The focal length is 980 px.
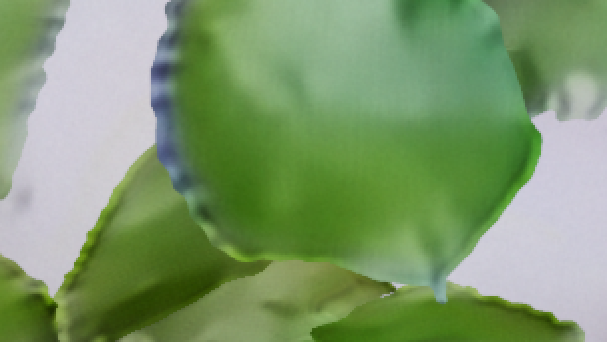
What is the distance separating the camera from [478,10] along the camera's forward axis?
0.15 meters

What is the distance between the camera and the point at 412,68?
15.4 cm

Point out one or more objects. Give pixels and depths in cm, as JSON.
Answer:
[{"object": "broad green leaf", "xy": [408, 82], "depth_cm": 15.5}]

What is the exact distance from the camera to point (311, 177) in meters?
0.15

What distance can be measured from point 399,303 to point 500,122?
4.4 centimetres

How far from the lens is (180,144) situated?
5.83 inches

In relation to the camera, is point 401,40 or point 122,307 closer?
point 401,40

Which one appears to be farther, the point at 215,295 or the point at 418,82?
the point at 215,295

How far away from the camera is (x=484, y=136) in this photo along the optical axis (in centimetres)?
15.7

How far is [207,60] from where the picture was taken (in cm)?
14.7

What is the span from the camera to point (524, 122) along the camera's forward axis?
15.4cm

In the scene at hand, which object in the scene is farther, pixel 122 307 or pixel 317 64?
pixel 122 307

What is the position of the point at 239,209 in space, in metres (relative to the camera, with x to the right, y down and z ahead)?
(-0.010, 0.006, 0.154)

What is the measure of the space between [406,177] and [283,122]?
0.077ft

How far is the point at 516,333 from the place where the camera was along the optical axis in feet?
0.60

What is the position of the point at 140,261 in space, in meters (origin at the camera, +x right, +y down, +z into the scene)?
(-0.029, 0.016, 0.173)

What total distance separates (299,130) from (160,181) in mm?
26

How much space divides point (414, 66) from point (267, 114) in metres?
0.03
